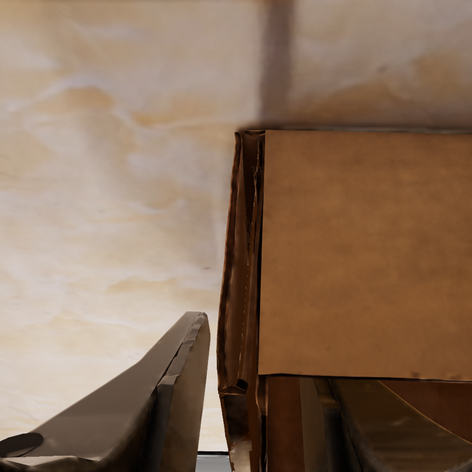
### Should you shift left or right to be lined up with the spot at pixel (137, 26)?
left

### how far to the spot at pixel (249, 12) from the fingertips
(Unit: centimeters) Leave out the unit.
7.1

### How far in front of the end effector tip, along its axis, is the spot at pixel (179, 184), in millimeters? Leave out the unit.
14

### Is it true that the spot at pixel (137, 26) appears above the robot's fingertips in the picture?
yes

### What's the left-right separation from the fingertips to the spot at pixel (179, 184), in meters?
left: 0.015

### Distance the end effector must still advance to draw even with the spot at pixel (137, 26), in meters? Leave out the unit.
0.008

